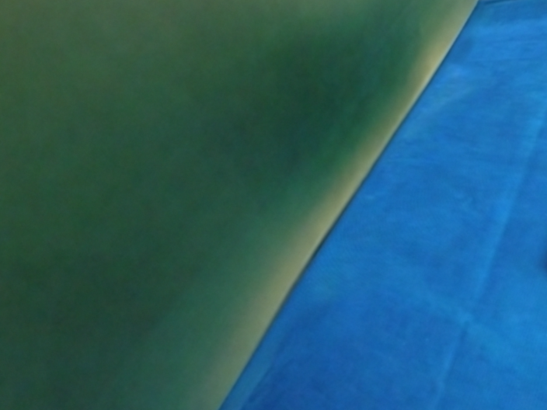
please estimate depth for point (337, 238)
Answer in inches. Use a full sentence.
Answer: By my estimate, point (337, 238) is 14.2 inches from the camera.
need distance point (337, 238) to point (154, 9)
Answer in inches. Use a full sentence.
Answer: The real-world distance between point (337, 238) and point (154, 9) is approximately 11.3 inches.
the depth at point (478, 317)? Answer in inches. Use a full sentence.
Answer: By my estimate, point (478, 317) is 9.0 inches from the camera.
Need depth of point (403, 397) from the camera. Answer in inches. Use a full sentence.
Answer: The distance from the camera to point (403, 397) is 8.5 inches.
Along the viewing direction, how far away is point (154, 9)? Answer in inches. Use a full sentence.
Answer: Point (154, 9) appears at a camera distance of 7.6 inches.
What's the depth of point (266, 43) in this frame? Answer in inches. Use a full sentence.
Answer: Point (266, 43) sits 10.1 inches from the camera.
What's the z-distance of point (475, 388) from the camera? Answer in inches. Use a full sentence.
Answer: Point (475, 388) appears at a camera distance of 7.7 inches.
